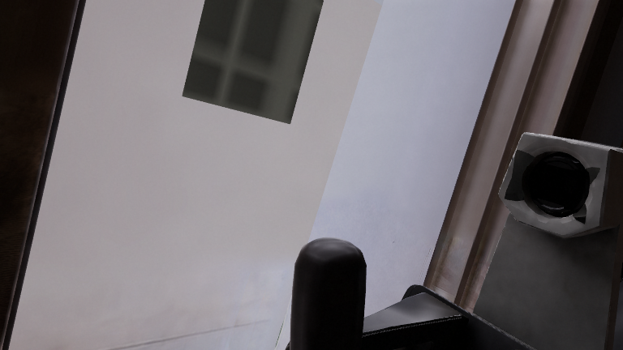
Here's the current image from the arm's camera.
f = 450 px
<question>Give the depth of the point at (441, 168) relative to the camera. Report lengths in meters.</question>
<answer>0.487</answer>
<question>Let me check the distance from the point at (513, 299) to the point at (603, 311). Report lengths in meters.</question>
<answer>0.032</answer>
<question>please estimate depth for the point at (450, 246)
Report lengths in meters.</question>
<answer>0.447</answer>
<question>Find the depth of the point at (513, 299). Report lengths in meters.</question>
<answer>0.172</answer>
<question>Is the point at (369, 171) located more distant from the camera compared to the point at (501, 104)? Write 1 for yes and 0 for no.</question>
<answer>1</answer>
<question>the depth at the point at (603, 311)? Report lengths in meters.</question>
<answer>0.146</answer>
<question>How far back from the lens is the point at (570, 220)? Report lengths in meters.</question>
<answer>0.141</answer>
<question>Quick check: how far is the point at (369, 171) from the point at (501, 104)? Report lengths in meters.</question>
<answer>0.177</answer>
